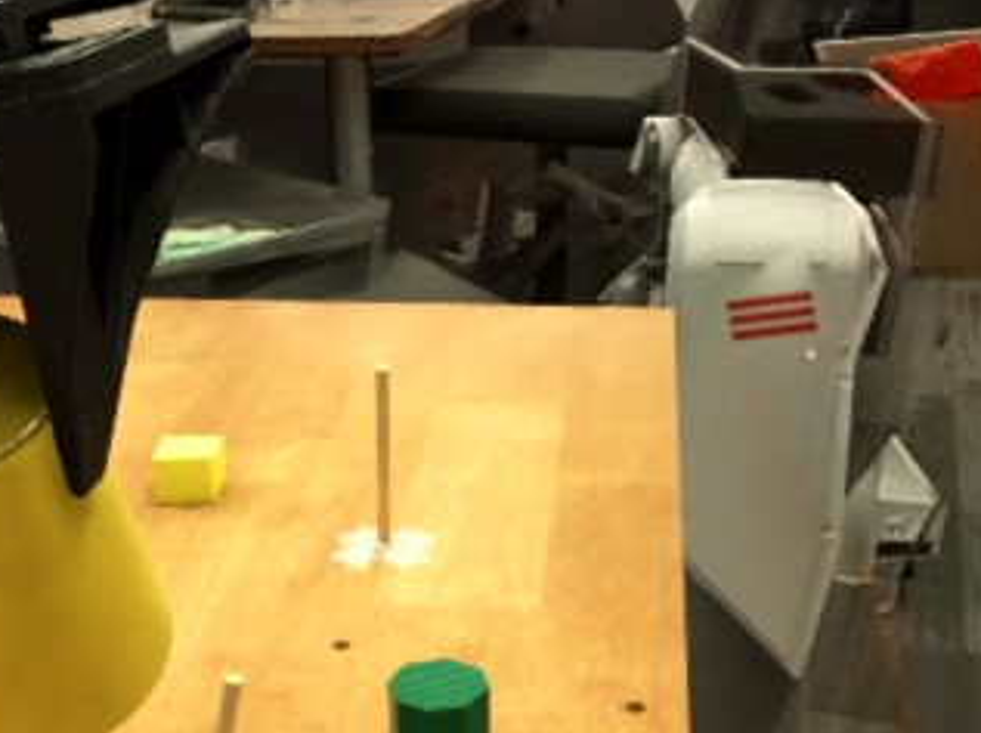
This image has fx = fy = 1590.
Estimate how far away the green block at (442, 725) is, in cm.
60.0
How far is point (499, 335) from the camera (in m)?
1.085
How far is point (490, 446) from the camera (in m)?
0.905
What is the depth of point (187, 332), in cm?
111.9
